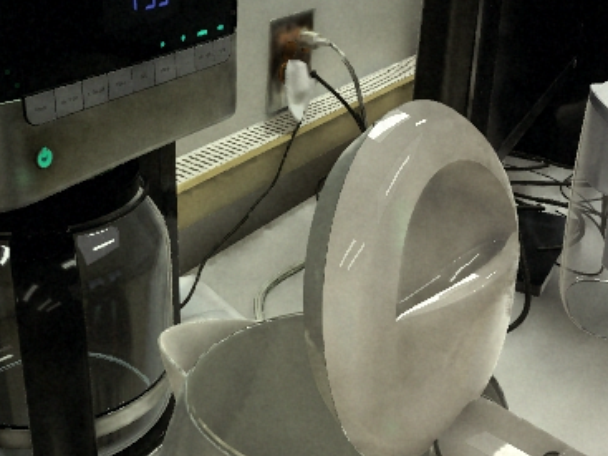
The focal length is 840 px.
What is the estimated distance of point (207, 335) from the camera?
335 millimetres

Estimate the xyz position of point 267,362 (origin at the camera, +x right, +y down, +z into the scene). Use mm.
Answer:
(-15, 54, 341)

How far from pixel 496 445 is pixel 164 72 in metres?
0.243

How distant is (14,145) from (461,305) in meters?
0.201

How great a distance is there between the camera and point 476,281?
229 millimetres

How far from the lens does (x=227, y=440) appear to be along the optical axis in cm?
35.5

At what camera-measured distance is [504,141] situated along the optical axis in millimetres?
934

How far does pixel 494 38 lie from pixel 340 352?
2.120 ft

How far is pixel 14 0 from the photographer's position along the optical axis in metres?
0.317

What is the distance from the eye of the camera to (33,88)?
0.336m

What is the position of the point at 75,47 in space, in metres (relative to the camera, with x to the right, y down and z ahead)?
(-0.096, -0.076, 0.350)

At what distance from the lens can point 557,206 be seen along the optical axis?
1.312 m

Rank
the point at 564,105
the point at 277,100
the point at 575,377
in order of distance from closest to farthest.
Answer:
the point at 575,377
the point at 277,100
the point at 564,105

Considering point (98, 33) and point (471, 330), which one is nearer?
point (471, 330)

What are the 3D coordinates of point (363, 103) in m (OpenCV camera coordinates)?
(0.089, -0.186, 1.282)

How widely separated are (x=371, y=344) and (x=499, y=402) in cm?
9.8

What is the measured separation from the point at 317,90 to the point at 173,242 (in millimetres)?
794

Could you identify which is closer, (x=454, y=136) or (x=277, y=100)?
(x=454, y=136)

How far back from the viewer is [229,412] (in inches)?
13.62

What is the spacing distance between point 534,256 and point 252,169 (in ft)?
1.252

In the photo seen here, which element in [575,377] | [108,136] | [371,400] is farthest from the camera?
[575,377]

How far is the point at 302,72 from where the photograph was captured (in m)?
1.160
